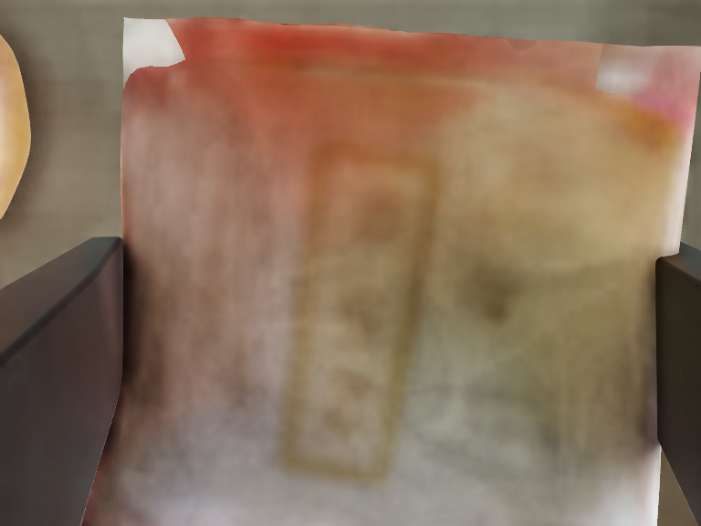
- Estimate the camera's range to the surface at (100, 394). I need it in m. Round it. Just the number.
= 0.10
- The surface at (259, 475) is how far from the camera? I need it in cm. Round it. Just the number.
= 10
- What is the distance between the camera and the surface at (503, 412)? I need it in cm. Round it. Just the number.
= 10
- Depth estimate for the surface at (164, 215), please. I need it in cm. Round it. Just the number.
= 10
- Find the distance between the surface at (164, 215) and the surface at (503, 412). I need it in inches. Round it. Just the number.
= 2
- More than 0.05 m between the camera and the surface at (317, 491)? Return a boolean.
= true
